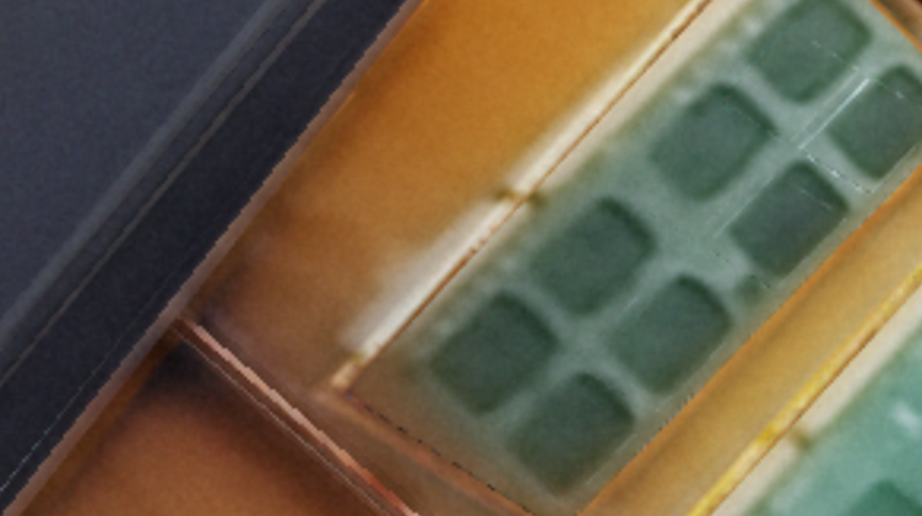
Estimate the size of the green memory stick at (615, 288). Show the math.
Physical size ≈ 6.8 cm
Endpoints: (447, 462), (880, 15)
Size in the image = √((880 − 447)² + (462 − 15)²) = 622 px
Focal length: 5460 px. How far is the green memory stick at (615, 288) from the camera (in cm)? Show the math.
Depth = focal length × physical size ÷ size in the image = 5460 × 6.8 ÷ 622 = 59.7 cm
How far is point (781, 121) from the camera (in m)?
0.59
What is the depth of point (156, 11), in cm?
57.9
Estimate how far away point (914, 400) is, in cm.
58.7
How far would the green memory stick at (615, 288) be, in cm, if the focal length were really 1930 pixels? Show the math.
Depth = focal length × physical size ÷ size in the image = 1930 × 6.8 ÷ 622 = 21.1 cm
